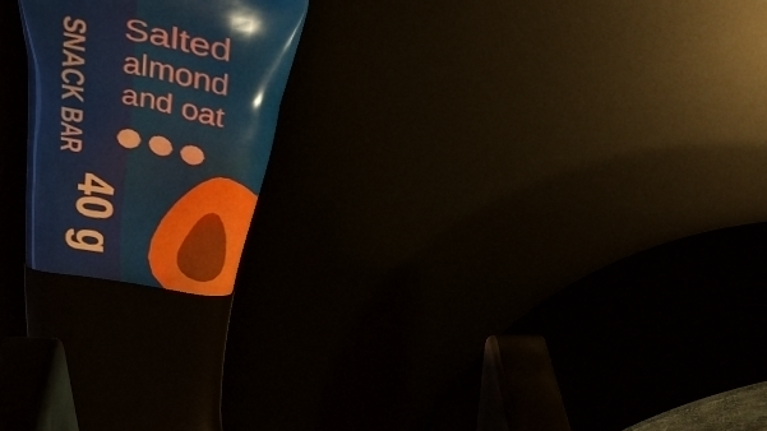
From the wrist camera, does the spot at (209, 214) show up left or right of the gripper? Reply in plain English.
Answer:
For the spot at (209, 214), it's left.
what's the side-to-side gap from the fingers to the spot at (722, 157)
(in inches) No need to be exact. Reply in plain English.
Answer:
Maybe 3 in to the right.
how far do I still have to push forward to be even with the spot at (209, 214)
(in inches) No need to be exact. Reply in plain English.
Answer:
3 in.
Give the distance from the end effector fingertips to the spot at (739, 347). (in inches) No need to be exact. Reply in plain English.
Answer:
About 4 in.
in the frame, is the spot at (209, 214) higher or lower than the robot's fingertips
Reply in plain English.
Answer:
In the frame, the spot at (209, 214) appears higher than the robot's fingertips.
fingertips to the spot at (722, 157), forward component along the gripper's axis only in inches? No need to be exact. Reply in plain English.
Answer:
3 in ahead.
